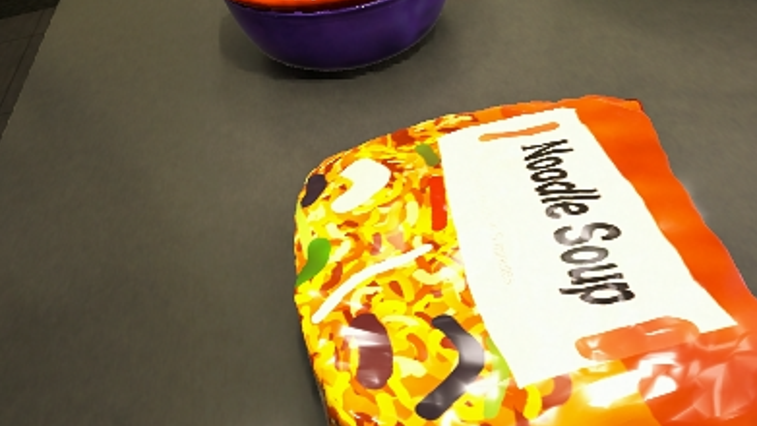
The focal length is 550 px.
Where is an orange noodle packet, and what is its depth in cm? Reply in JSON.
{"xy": [622, 349], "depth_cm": 14.6}
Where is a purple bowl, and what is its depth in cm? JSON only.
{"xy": [312, 39], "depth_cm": 27.9}
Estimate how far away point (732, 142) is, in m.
0.237
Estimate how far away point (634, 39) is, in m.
0.292
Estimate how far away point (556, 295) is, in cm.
15.8
